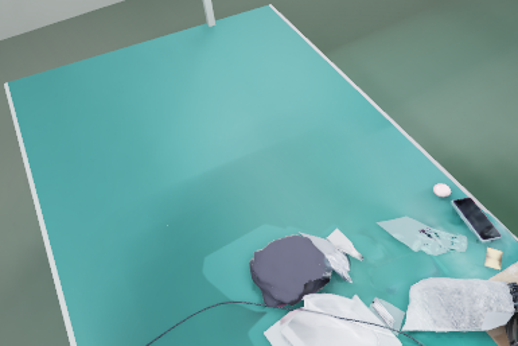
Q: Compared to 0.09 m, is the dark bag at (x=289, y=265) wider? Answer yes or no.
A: yes
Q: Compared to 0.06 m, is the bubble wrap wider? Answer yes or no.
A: yes
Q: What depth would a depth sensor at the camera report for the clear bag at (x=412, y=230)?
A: It's about 1.36 m away.
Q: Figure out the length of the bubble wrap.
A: It's 0.25 m long.
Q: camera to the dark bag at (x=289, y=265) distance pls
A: 1.25 m, roughly.
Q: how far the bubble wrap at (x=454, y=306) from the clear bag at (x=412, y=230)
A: Estimated: 0.27 m.
